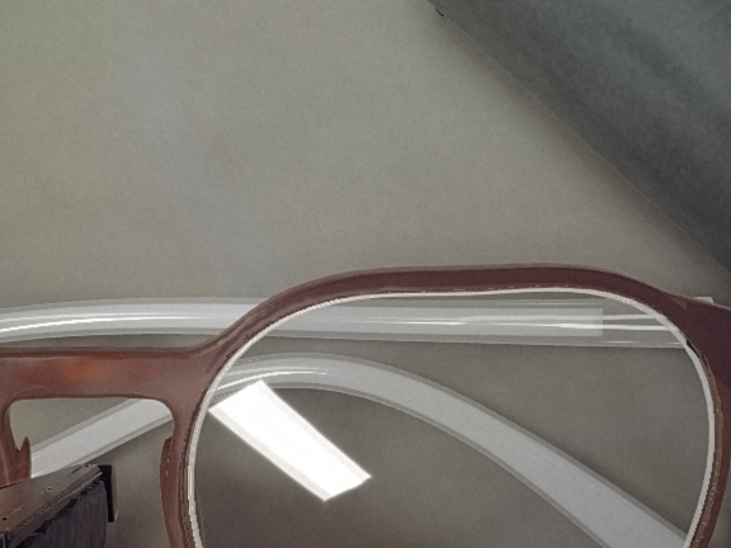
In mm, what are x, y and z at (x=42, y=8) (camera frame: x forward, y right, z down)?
(140, -40, -33)

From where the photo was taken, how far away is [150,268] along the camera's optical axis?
0.13 meters

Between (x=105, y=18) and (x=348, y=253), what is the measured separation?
1.70 inches

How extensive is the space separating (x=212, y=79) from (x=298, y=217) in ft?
0.07

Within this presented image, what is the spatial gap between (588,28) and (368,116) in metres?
0.03

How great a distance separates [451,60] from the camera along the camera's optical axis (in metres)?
0.14

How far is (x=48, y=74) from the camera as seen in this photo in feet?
0.45

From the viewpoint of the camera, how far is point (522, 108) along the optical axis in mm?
135

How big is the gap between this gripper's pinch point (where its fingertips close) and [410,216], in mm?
35

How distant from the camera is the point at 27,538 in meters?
0.08

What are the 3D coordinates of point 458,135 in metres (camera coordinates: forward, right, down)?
(0.134, 0.011, -0.016)

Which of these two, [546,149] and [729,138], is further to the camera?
[546,149]

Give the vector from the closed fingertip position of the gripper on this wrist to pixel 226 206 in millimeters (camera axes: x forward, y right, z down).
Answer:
(22, -22, -28)

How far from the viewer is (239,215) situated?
0.13 m

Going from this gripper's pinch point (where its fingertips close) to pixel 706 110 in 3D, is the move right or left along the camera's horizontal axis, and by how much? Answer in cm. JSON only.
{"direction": "right", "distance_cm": 2.6}

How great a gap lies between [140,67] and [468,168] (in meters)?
0.04

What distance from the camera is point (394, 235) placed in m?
0.13

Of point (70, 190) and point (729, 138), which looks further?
point (70, 190)

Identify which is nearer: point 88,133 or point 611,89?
point 611,89

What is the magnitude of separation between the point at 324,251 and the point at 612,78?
37 millimetres

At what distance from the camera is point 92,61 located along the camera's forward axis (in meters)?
0.14

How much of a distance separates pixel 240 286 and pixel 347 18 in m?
0.04

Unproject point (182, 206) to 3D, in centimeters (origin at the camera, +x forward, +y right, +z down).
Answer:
(13.1, -2.1, -0.8)

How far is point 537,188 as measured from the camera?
0.13m
